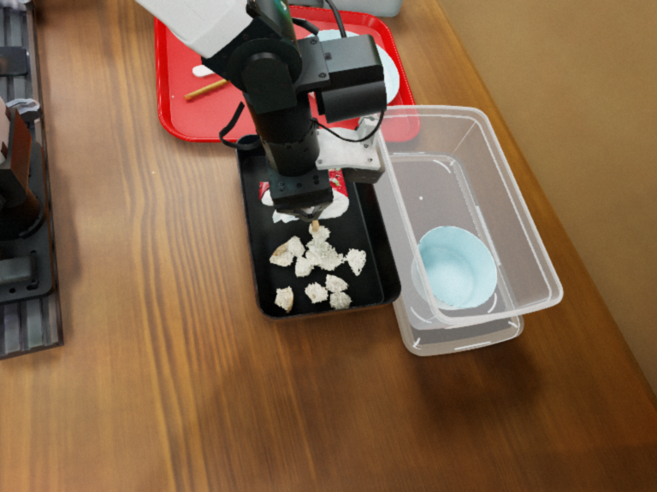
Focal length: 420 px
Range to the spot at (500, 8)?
The camera sees the spot at (500, 8) at a depth of 761 millimeters.
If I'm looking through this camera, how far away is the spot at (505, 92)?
From the lens, the spot at (505, 92) is about 783 millimeters away.
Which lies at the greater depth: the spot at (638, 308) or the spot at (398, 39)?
Of the spot at (638, 308) and the spot at (398, 39), the more remote from the camera is the spot at (398, 39).
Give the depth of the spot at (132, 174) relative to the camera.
The distance from the camera to the spot at (132, 174) comes out to 582 millimeters.
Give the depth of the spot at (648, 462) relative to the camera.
Measured from the camera, the spot at (648, 462) is 560 millimeters away.
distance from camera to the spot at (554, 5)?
The spot at (554, 5) appears at a camera distance of 655 millimeters.
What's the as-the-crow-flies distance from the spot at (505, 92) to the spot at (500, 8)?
The actual distance between the spot at (505, 92) and the spot at (500, 8) is close to 149 millimeters.
